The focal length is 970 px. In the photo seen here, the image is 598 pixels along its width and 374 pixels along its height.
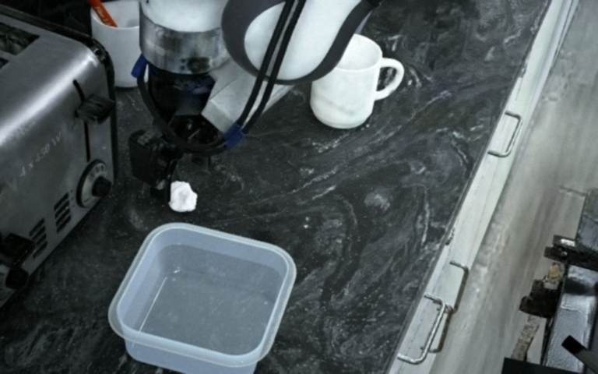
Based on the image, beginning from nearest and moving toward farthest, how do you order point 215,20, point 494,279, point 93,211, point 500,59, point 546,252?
point 215,20
point 93,211
point 546,252
point 500,59
point 494,279

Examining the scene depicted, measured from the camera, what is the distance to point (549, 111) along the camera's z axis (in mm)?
2690

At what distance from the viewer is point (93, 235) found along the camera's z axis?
1.00m

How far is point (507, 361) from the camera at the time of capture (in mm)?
391

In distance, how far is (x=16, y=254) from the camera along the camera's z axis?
0.85m

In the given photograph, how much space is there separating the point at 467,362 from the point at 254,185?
3.580 ft

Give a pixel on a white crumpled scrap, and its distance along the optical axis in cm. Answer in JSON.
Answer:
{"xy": [184, 197], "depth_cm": 103.7}

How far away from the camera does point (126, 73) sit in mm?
1166

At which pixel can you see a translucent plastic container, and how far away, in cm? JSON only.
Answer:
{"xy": [195, 291], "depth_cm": 95.6}

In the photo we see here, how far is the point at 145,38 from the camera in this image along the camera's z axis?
0.87 m

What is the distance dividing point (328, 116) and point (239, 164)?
0.13 m

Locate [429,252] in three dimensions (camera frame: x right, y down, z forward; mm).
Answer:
(138, 69, 1025)

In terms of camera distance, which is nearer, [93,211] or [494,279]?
[93,211]

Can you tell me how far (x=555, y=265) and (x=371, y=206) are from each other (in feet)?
0.85

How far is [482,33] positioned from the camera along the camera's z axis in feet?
4.41

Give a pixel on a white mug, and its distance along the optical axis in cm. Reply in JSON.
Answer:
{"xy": [357, 96], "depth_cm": 112.5}

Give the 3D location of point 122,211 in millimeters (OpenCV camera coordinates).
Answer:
(-188, 26, 1030)

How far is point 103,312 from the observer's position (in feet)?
3.05

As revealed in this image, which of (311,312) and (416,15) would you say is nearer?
(311,312)

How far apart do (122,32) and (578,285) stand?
61.9 centimetres
